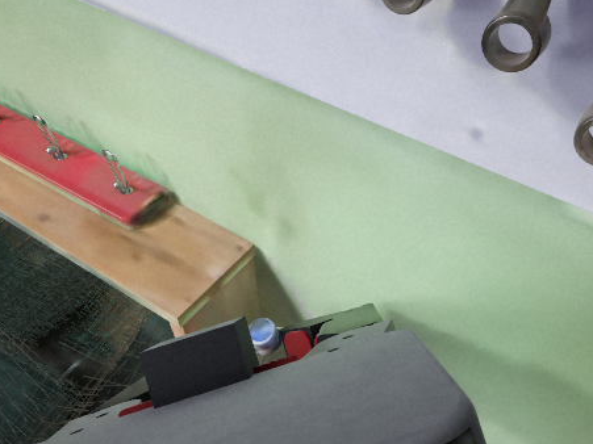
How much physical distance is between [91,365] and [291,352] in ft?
0.920

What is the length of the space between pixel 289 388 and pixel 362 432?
0.205ft

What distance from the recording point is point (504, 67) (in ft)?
0.487

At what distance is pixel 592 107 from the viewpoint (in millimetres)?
145

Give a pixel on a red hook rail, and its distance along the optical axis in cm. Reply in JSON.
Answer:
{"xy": [71, 159], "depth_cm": 43.8}

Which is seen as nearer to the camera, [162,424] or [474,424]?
[474,424]

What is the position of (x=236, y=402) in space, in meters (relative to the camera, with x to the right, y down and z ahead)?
(-0.020, 0.060, 0.167)

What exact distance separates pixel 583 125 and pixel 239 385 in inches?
5.95

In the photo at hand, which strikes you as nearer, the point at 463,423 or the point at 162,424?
the point at 463,423

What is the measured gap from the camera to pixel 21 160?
43.7cm

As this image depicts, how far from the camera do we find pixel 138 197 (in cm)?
40.8

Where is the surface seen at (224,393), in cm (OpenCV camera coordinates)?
(-2.7, 6.4, 18.8)

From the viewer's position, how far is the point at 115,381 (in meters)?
0.433

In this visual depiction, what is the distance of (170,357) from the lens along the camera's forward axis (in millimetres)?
204

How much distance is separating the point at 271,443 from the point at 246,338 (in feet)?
0.328

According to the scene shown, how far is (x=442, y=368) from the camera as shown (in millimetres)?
128

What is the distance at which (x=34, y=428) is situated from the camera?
0.444m

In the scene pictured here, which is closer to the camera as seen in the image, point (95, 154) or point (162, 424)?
point (162, 424)
